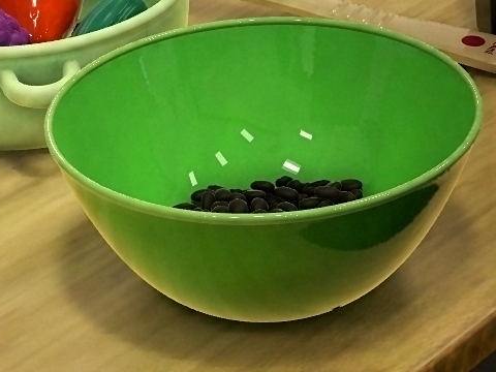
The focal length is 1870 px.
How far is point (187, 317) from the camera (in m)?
0.69
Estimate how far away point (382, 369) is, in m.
0.65
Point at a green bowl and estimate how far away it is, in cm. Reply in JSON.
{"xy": [408, 117], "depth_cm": 72.2}
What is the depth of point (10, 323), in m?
0.70
